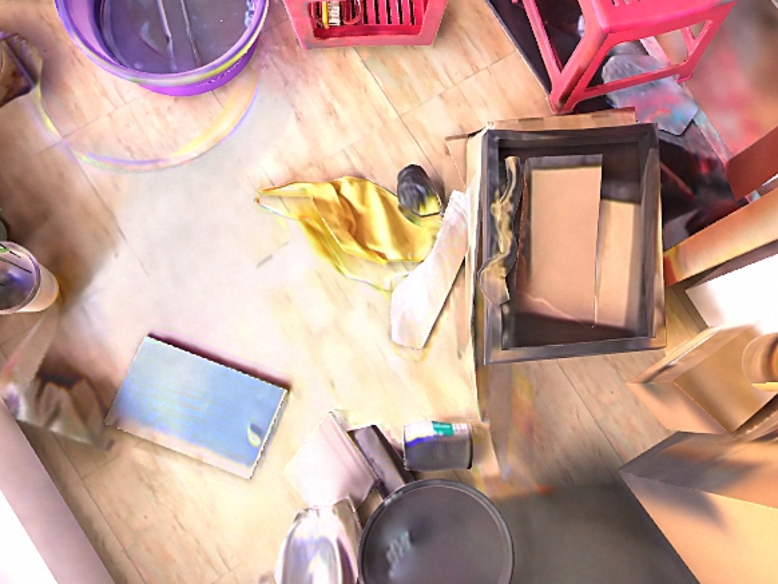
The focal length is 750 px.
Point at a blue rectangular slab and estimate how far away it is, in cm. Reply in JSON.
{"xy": [174, 406], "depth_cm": 144.0}
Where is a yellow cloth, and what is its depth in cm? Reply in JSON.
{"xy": [342, 202], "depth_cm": 150.6}
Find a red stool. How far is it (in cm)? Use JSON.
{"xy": [596, 36], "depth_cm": 133.9}
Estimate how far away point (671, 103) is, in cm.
161.6
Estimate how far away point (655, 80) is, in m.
1.62
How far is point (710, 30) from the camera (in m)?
1.45
